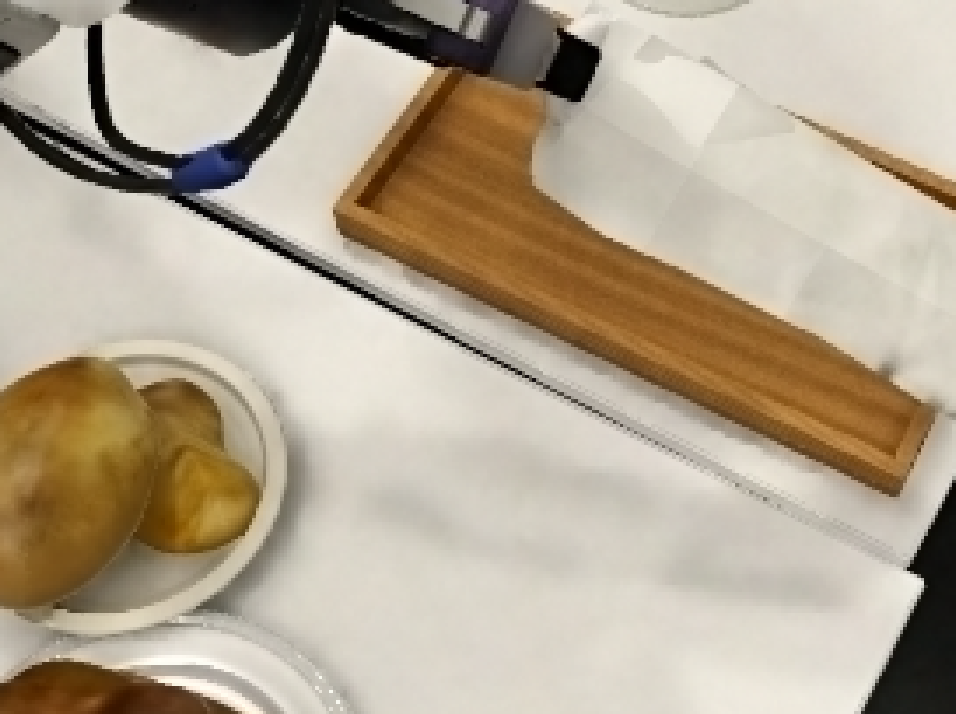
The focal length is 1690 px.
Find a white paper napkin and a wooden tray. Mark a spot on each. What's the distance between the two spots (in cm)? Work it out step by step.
White paper napkin: pixel (901, 267), depth: about 63.5 cm
Wooden tray: pixel (779, 425), depth: about 79.0 cm
Offset across the image: about 8.7 cm
Depth offset = 79.0 - 63.5 = 15.5 cm
Distance = sqrt(offset across the image^2 + depth offset^2) = sqrt(8.7^2 + 15.5^2) = 17.8 cm
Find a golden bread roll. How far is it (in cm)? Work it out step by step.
Position in the image: (92, 446)
Edges: (60, 360), (67, 594)
Span in pixels = sqrt((67 - 60)^2 + (594 - 360)^2) = 234 px
Physical span: about 10.1 cm
Depth = focal length * physical span / span in pixels = 1690 * 10.1 / 234 = 72.9 cm
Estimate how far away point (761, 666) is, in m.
0.751
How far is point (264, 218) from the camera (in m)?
0.864
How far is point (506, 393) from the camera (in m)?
0.817
